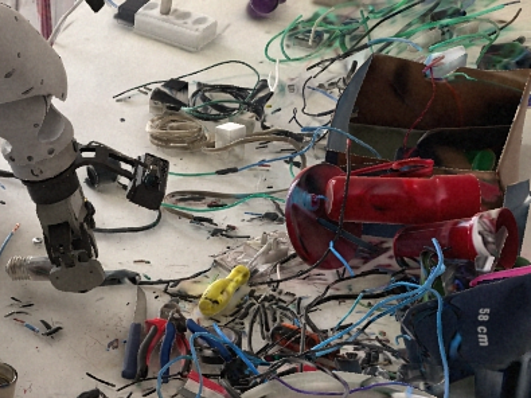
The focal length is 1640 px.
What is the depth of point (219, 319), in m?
1.862
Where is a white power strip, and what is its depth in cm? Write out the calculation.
Location: (198, 27)
Edges: (121, 4), (216, 35)
Apparent size = √((216 − 121)² + (35 − 4)²) = 100 px
Actual size ≈ 16.4 cm
Depth = focal length × actual size / apparent size = 1640 × 16.4 / 100 = 269.0 cm
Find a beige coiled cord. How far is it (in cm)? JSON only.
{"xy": [174, 123], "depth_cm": 226.4}
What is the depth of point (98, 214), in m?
2.066
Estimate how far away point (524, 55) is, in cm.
244.9
